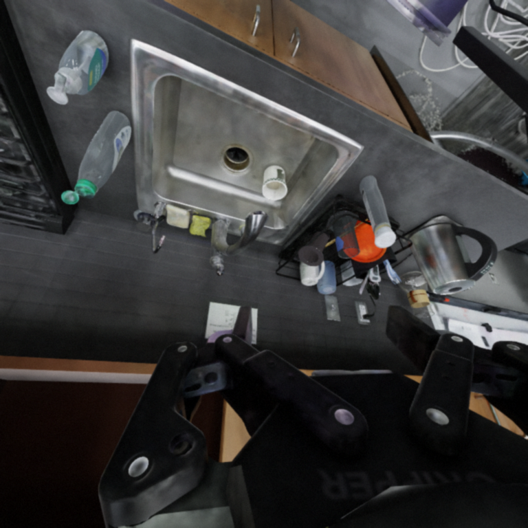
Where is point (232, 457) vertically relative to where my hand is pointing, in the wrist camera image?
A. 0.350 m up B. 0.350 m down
B. 0.350 m down
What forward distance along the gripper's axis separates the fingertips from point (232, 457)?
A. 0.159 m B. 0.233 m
A. 0.159 m
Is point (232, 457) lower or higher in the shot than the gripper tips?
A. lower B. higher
A. lower
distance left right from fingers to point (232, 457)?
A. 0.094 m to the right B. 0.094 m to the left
B. 0.094 m to the left
